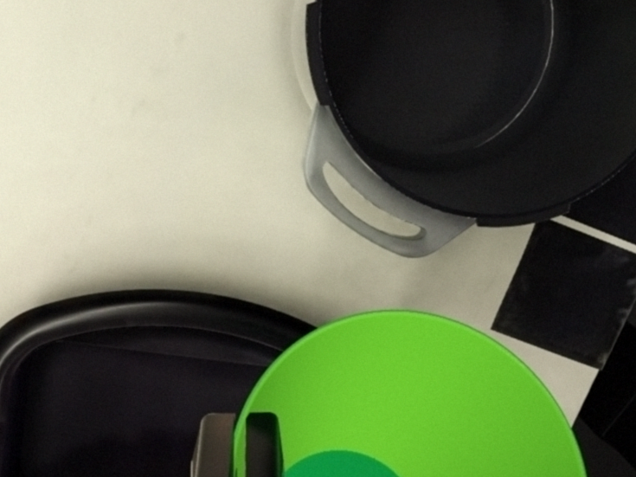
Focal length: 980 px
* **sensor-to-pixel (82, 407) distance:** 38 cm.
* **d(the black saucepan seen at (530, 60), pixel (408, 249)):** 12 cm.
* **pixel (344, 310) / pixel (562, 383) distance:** 10 cm.
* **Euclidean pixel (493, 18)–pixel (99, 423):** 22 cm.
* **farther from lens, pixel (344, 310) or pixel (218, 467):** Pixel (344, 310).
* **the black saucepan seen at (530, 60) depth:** 38 cm.
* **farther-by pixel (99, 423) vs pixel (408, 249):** 9 cm.
